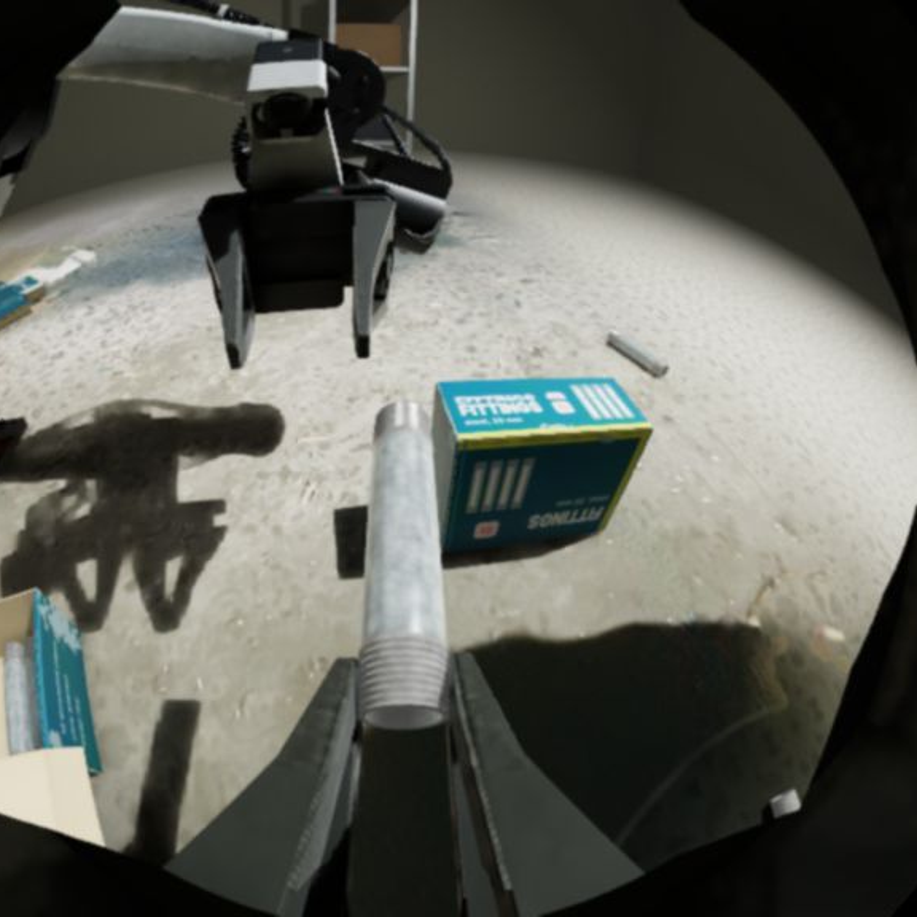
Query: Which is nearer to the fingers' tips: the silver pipe at x=11, y=702 or the blue cardboard box at x=558, y=449?
Result: The blue cardboard box.
